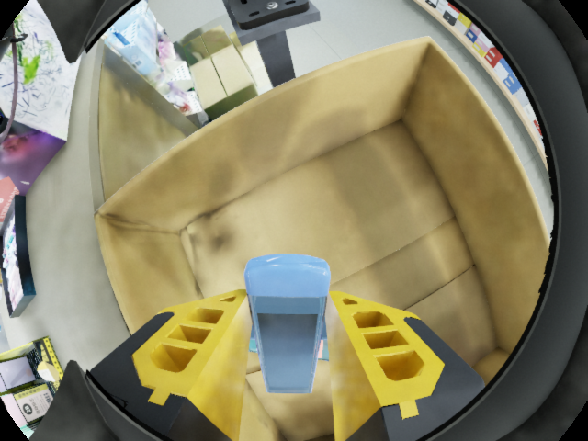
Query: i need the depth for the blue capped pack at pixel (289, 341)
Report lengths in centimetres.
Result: 9.8 cm
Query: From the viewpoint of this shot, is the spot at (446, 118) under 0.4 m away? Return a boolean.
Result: true
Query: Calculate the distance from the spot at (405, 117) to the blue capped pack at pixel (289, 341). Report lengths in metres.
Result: 0.285 m
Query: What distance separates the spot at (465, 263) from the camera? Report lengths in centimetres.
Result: 24.3 cm
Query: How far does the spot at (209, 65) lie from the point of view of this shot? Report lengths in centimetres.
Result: 89.8 cm
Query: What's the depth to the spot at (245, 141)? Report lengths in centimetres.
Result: 18.8 cm
